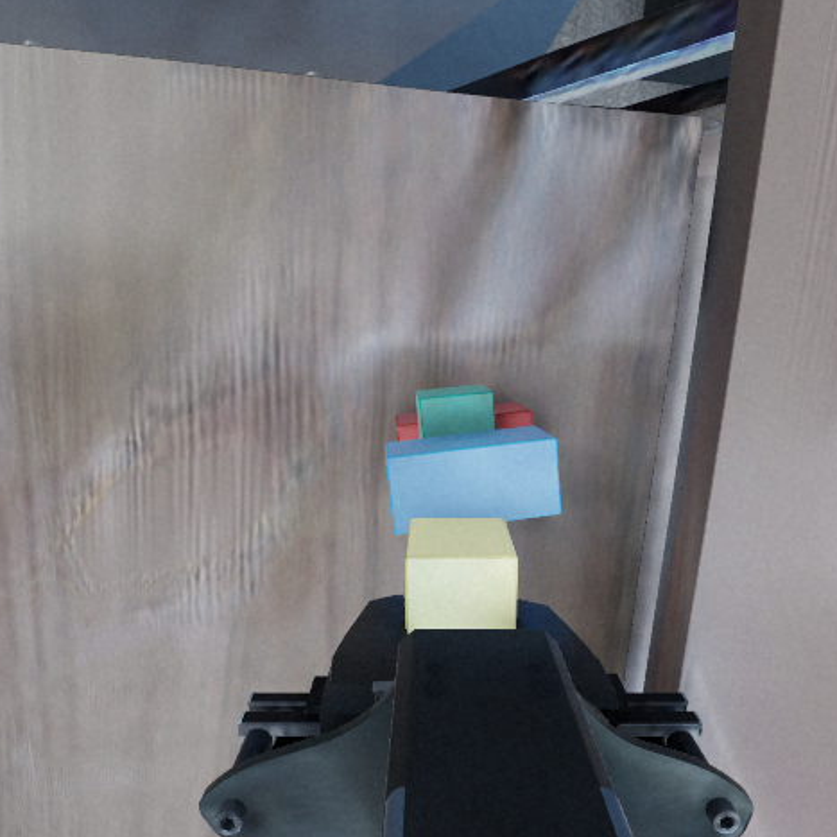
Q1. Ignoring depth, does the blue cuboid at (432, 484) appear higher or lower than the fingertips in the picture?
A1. higher

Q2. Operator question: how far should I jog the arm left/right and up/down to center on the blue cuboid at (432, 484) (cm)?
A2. 0.7 cm left, then 3.4 cm up

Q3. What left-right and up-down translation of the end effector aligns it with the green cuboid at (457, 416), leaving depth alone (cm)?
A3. 0.3 cm right, then 5.2 cm up

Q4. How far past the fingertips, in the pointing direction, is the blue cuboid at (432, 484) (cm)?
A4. 3.4 cm

